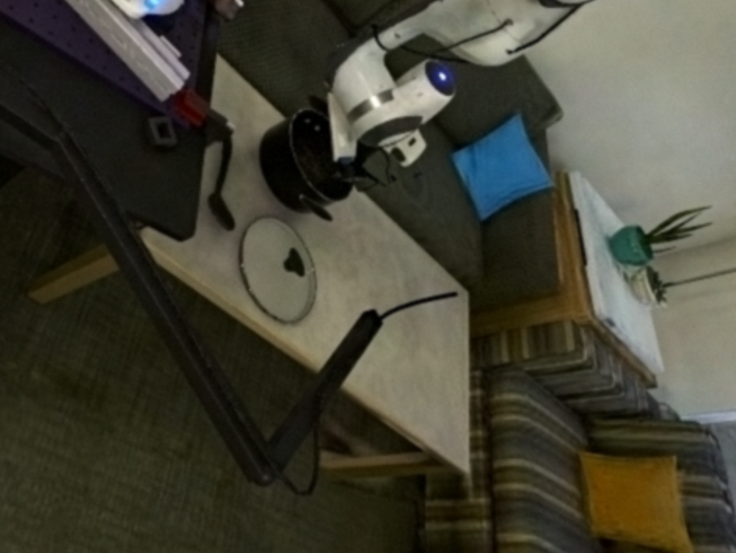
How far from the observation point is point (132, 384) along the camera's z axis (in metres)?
1.507

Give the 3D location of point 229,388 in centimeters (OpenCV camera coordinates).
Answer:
(-11.9, 9.3, 53.6)

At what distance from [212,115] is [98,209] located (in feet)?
1.115

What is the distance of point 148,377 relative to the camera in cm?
155.1

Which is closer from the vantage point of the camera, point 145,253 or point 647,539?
point 145,253

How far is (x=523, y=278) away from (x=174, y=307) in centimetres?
186.2

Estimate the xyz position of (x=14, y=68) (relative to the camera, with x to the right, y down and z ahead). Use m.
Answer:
(-0.380, -0.224, 0.612)

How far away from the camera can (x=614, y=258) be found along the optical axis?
2.599 m

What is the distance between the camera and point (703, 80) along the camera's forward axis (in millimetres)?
2516

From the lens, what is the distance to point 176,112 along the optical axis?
79.2cm

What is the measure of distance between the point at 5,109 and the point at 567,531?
2.099 m

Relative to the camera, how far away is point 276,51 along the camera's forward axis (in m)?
1.619

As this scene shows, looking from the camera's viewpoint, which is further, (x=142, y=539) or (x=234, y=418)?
(x=142, y=539)

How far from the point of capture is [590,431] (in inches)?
101.50

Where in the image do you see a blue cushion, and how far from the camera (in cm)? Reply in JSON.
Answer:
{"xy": [509, 151], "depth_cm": 233.4}

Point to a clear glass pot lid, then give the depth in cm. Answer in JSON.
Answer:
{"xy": [289, 281], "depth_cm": 135.0}

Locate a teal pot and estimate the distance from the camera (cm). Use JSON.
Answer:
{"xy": [628, 247], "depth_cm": 253.6}

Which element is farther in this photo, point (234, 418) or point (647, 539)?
point (647, 539)

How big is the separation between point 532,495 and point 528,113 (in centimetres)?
123.0

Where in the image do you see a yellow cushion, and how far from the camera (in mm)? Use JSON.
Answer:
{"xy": [639, 519], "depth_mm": 2285}

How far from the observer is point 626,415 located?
2.567 meters
